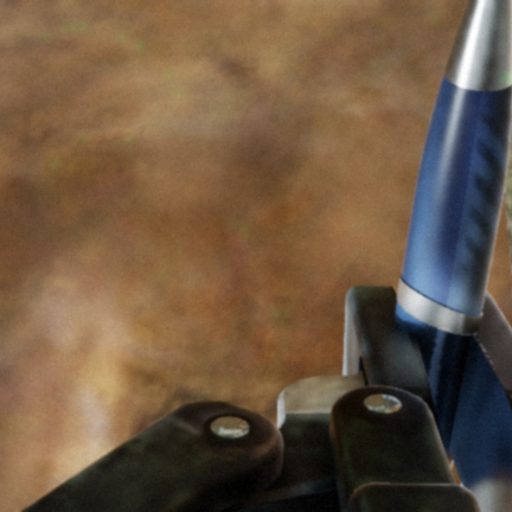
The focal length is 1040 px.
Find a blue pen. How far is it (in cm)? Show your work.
Pixel: (449, 147)
Endpoints: (410, 221), (496, 236)
Apparent size = √((496 - 410)² + (236 - 221)²) = 87 px
Physical size ≈ 1.1 cm
Depth = focal length × physical size / apparent size = 1040 × 1.1 / 87 = 13.1 cm
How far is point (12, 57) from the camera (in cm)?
15.6
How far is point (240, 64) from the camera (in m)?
0.175
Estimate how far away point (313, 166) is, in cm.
19.9
